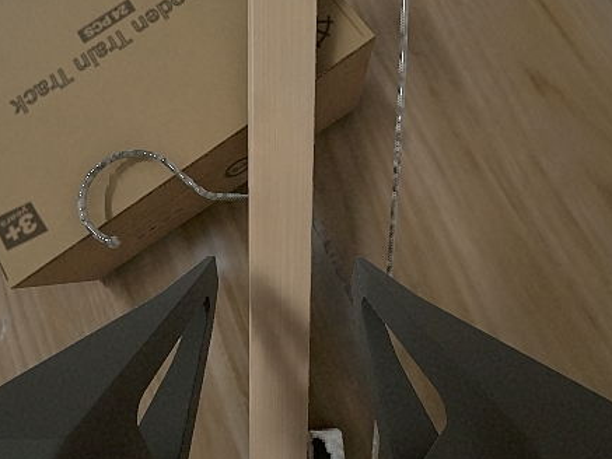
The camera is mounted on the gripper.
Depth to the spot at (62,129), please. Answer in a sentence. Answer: Looking through the camera, the spot at (62,129) is about 0.132 m away.
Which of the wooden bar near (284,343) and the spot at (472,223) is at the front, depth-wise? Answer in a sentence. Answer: When the wooden bar near (284,343) and the spot at (472,223) are compared by distance to the camera, the closer is the wooden bar near (284,343).
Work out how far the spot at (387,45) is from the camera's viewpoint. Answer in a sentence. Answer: The spot at (387,45) lies at roughly 0.206 m from the camera.
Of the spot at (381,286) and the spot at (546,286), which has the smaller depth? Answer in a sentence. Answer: For the spot at (381,286) versus the spot at (546,286), closer to the camera is the spot at (381,286).
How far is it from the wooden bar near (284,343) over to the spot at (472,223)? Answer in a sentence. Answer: Measured in 3D, the distance from the wooden bar near (284,343) to the spot at (472,223) is 0.134 m.
